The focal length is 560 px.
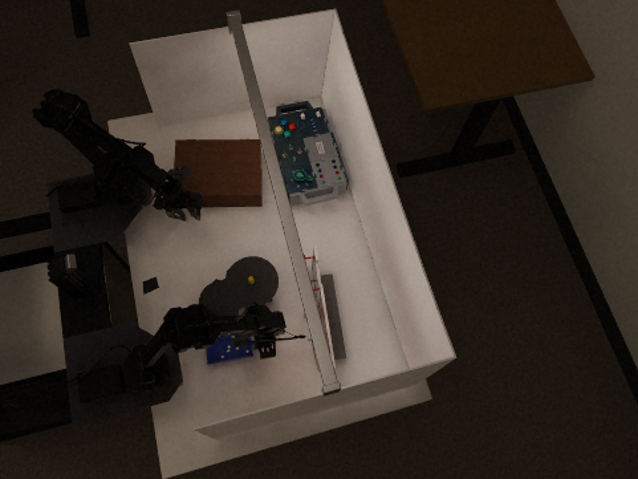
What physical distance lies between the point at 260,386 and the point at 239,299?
0.910 ft

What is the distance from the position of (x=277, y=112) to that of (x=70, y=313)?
0.942m

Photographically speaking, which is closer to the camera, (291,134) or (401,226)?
(401,226)

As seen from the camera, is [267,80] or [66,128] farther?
[267,80]

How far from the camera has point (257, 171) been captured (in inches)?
74.82

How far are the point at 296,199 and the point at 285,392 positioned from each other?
631mm

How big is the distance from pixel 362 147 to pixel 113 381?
3.222 feet

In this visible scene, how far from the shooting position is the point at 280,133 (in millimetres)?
1969

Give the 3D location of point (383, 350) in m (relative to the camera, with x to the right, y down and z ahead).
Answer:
(0.209, 0.357, 1.798)

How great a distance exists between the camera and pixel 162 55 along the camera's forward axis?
5.568ft

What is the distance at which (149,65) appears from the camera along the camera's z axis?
172.7cm

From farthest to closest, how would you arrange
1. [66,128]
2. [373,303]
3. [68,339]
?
[373,303] > [68,339] > [66,128]

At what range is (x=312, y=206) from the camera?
196.8cm

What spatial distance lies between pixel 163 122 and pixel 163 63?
0.335 metres

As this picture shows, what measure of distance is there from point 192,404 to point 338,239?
69.9 cm

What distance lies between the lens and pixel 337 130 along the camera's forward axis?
6.549 ft

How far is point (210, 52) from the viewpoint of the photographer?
1.740m

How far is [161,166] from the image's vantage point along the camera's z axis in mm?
1998

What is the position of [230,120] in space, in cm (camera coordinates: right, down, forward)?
(-32.7, -44.1, 207.8)

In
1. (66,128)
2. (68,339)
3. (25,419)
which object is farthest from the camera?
(25,419)

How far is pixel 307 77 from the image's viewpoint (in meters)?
1.999

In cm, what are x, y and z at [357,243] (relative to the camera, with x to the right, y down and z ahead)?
(13.3, 1.3, 192.6)
